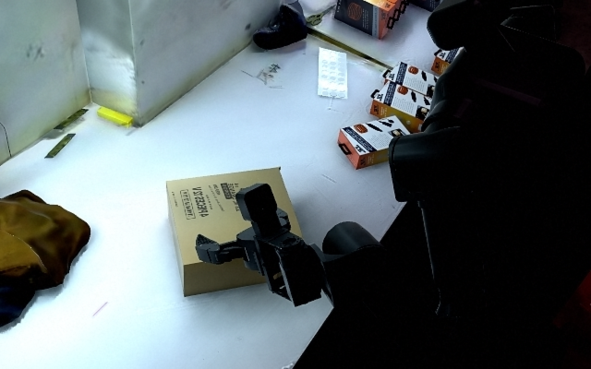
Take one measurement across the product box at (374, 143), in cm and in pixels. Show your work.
Physical size ≈ 11.1 cm
Endpoints: (369, 121), (379, 163)
Size in the image = sqrt((379 - 369)^2 + (163 - 121)^2) = 43 px
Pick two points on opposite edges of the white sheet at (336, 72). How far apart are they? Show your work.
Physical size ≈ 8.3 cm
Endpoints: (318, 72), (347, 73)
Size in the image = sqrt((347 - 318)^2 + (73 - 72)^2) = 29 px
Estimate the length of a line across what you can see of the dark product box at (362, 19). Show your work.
Physical size ≈ 18.1 cm
Endpoints: (337, 19), (395, 19)
Size in the image = 395 - 337 = 58 px
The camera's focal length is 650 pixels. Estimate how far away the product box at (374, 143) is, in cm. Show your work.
Distance = focal length * physical size / size in the image = 650 * 11.1 / 43 = 167.8 cm
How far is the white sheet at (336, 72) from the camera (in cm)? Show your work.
Distance = focal length * physical size / size in the image = 650 * 8.3 / 29 = 186.0 cm
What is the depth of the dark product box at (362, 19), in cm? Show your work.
Distance = focal length * physical size / size in the image = 650 * 18.1 / 58 = 202.8 cm
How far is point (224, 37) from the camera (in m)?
1.745
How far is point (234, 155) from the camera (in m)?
1.567
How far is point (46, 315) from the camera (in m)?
1.222
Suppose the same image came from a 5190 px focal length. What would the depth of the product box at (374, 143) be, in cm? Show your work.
Distance = focal length * physical size / size in the image = 5190 * 11.1 / 43 = 1339.7 cm
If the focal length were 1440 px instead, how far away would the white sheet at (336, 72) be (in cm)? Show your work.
Distance = focal length * physical size / size in the image = 1440 * 8.3 / 29 = 412.1 cm
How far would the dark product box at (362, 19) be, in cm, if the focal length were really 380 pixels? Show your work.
Distance = focal length * physical size / size in the image = 380 * 18.1 / 58 = 118.6 cm
